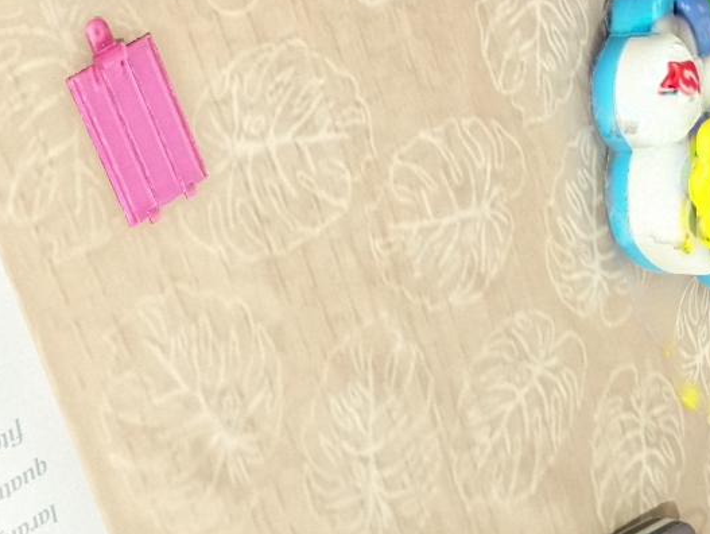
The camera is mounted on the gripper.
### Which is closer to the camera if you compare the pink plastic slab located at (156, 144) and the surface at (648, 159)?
The pink plastic slab located at (156, 144)

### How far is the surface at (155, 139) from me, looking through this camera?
0.464 metres

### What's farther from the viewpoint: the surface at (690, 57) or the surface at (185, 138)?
The surface at (690, 57)

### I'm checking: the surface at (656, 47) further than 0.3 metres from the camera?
Yes

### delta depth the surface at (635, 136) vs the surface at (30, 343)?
0.188 metres

